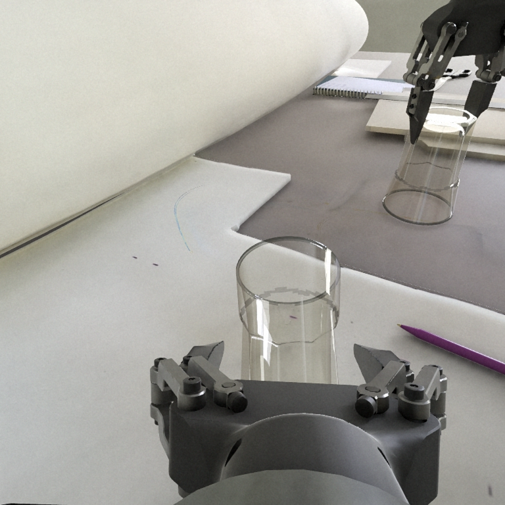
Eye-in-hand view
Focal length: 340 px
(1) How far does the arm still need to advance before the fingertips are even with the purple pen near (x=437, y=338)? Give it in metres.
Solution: 0.047 m
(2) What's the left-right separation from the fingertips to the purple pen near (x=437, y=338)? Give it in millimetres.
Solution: 122 mm right
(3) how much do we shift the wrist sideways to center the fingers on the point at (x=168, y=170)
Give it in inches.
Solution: 7.1 in left
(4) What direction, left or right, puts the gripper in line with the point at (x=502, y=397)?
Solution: right
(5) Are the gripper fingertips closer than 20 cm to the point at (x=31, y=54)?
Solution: no
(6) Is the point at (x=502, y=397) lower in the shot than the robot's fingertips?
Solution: yes
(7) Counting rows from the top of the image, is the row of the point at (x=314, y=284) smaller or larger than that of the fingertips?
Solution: smaller
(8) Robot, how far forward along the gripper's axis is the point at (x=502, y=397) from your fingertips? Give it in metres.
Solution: 0.018 m
